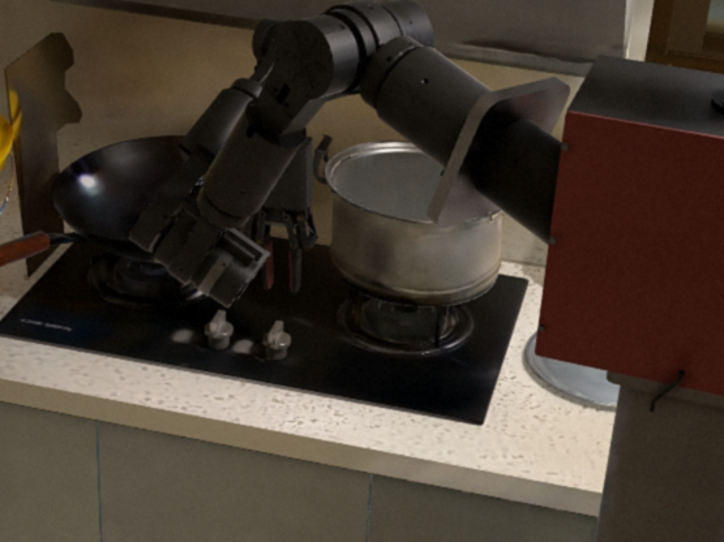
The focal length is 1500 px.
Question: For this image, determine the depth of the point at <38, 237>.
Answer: 2.13m

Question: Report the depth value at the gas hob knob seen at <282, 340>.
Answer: 2.15m

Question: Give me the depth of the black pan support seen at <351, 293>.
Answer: 2.19m

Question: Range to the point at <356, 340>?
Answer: 2.20m

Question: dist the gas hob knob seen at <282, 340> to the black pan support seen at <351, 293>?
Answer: 0.13m

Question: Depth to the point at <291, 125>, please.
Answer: 1.61m

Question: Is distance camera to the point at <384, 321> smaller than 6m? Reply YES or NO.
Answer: YES

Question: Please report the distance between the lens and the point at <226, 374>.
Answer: 2.11m

